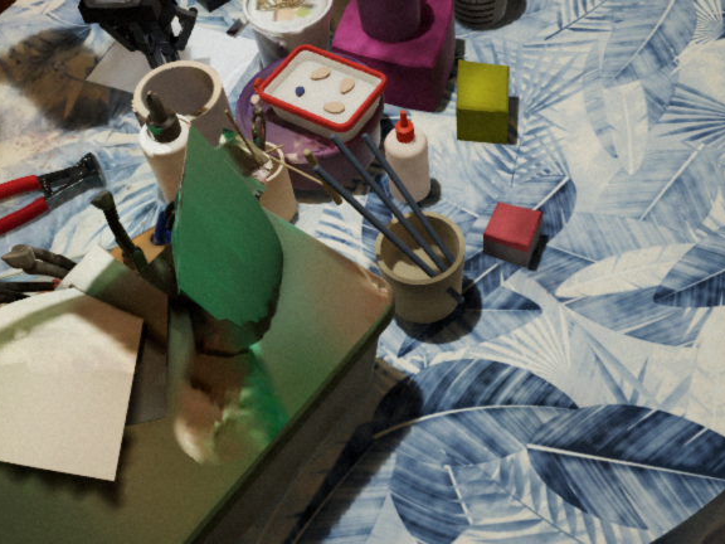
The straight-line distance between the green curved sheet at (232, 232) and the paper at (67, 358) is 7.5 inches.
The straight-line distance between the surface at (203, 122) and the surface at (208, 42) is 12.9 inches.
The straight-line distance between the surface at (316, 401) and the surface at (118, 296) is 8.7 inches.
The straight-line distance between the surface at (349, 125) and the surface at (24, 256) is 14.7 inches.
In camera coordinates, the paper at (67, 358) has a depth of 33.6 inches.
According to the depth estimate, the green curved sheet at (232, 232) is 33.2 inches from the camera.
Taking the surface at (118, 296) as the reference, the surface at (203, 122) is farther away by 5.8 inches.
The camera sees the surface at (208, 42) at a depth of 51.8 inches.
